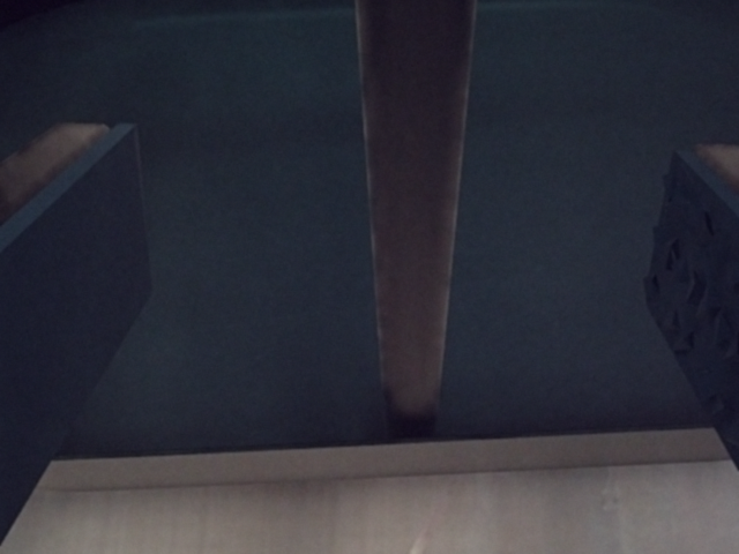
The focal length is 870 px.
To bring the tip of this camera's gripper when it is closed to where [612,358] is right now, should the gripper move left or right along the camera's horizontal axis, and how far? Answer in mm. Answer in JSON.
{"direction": "right", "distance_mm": 56}

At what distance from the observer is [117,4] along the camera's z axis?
26.5 cm

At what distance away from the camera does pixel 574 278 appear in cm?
22.1

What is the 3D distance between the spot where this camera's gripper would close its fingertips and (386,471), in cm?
11.0

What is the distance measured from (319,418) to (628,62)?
0.138 metres

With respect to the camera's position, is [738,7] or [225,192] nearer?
[225,192]

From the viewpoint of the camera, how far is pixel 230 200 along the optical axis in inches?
9.17

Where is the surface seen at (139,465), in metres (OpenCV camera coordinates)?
(-0.047, 0.039, 0.179)

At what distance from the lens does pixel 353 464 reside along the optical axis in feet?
0.613

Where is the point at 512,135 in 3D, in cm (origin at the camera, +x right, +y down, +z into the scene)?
(4.0, -3.9, 24.1)

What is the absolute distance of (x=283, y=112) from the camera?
24.6 centimetres

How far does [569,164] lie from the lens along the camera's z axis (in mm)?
237

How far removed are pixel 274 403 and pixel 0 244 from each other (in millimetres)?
148

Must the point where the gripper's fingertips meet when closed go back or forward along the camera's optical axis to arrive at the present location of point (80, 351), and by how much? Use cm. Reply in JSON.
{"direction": "back", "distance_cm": 1.8}

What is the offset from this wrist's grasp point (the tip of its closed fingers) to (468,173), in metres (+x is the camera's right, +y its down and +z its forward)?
(0.024, -0.022, 0.139)

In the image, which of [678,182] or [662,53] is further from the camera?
[662,53]

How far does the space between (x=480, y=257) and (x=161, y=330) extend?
8.3 cm

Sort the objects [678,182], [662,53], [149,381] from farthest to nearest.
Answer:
[662,53], [149,381], [678,182]

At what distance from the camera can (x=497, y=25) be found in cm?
25.9

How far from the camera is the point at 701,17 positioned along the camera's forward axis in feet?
0.852

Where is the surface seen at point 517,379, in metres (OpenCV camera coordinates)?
(0.036, 0.025, 0.209)

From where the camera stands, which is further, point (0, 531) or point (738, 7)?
point (738, 7)

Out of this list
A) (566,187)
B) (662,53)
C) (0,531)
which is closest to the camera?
(0,531)

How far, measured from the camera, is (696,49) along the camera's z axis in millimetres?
254

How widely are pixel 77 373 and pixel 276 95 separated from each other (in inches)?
7.15

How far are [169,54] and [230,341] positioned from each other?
0.310 ft

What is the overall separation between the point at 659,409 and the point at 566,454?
0.032 meters
